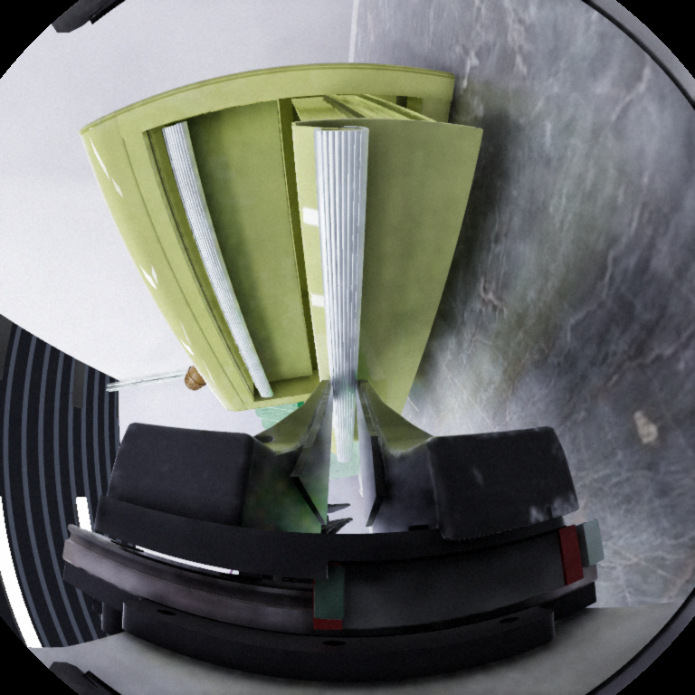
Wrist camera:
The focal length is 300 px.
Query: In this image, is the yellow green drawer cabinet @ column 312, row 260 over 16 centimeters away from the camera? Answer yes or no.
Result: no
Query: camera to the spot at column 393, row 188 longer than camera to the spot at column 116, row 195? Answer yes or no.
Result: no
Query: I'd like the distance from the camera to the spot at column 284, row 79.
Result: 8.8 centimeters
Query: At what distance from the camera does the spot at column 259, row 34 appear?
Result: 19.3 centimeters
